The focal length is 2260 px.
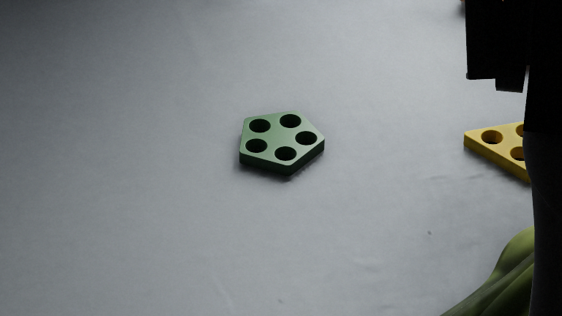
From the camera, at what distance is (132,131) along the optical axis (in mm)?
1341

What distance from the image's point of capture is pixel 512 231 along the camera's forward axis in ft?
4.19

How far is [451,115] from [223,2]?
17.9 cm

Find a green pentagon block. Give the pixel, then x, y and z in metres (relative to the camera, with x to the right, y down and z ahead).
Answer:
[290,138], at (0.006, -0.011, 1.324)

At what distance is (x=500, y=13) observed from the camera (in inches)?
48.90

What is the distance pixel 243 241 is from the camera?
126.8 centimetres

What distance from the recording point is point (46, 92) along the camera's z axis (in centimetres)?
136.8

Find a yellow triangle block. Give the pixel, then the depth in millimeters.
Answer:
(508, 140), 1324 millimeters

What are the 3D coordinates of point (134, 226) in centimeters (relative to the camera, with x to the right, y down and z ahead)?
(-8.3, 3.9, 127.7)

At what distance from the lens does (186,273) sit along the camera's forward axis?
1248 millimetres

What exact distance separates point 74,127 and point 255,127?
0.11 m

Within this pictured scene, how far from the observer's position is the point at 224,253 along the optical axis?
1260mm

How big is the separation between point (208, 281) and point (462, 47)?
10.32 inches

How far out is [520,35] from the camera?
2.616 feet

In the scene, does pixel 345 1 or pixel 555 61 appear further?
pixel 345 1

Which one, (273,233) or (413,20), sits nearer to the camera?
(273,233)

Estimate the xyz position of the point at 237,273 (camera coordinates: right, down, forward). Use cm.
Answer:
(-2.4, 6.4, 124.8)

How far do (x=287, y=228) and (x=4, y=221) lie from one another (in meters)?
0.16

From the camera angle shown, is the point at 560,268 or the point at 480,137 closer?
the point at 560,268
